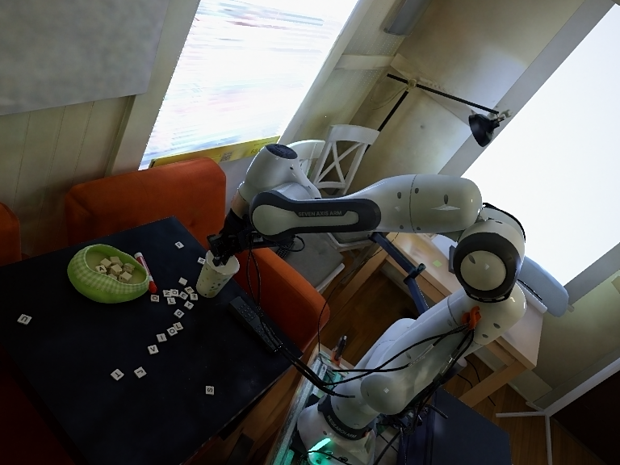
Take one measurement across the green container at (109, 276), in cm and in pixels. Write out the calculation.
Real size ≈ 16.9 cm
Edge pixels: (72, 258), (144, 293)
Apparent size = sqrt((144 - 72)^2 + (293 - 258)^2) = 80 px
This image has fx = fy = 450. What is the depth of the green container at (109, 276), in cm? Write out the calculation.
Distance from the camera = focal length * real size / apparent size = 450 * 16.9 / 80 = 95.1 cm
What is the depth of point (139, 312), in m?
1.02
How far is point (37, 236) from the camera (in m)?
1.36
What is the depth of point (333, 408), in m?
1.03
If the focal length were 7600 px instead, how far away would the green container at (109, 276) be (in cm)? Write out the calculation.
Distance from the camera = focal length * real size / apparent size = 7600 * 16.9 / 80 = 1605.5 cm
